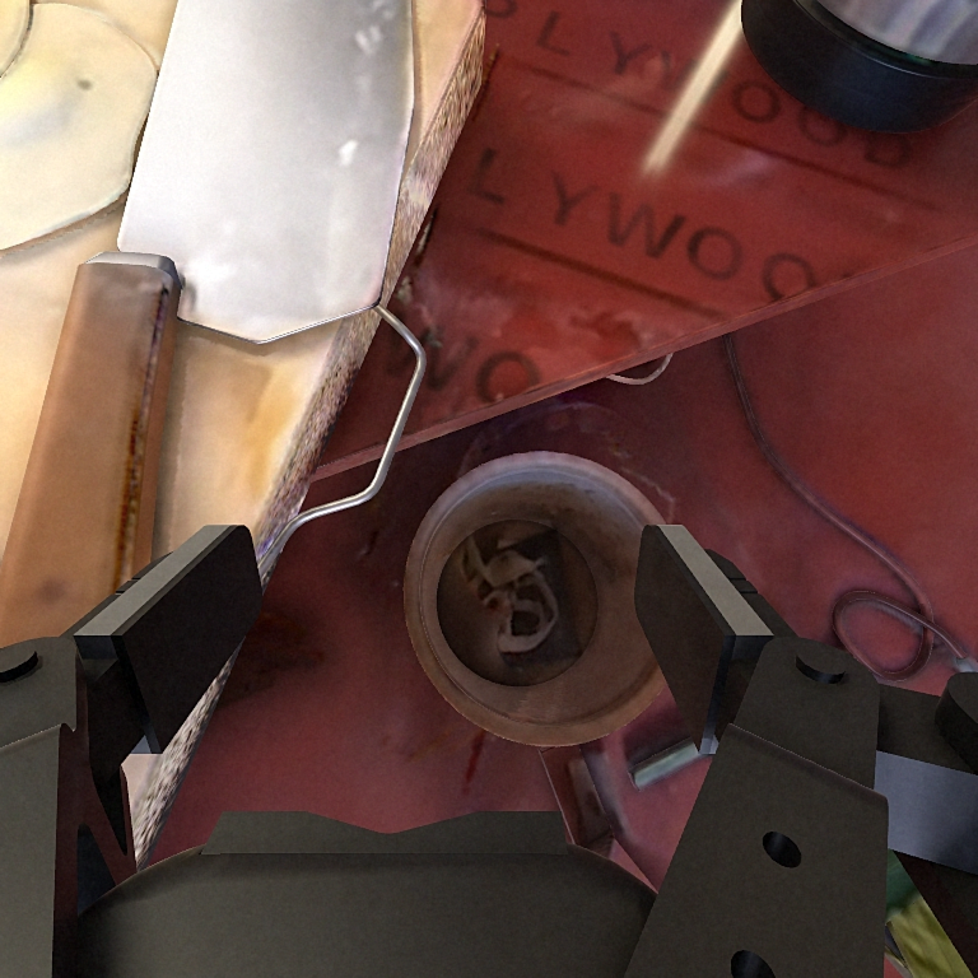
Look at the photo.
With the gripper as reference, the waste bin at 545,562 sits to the right.
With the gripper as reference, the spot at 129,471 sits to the left.
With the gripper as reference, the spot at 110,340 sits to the left.
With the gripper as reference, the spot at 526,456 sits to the right.
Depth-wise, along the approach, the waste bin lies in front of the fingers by 361 mm.
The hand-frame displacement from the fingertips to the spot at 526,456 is 38 mm to the right, 69 mm down and 276 mm forward.
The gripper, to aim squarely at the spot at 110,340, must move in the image up.
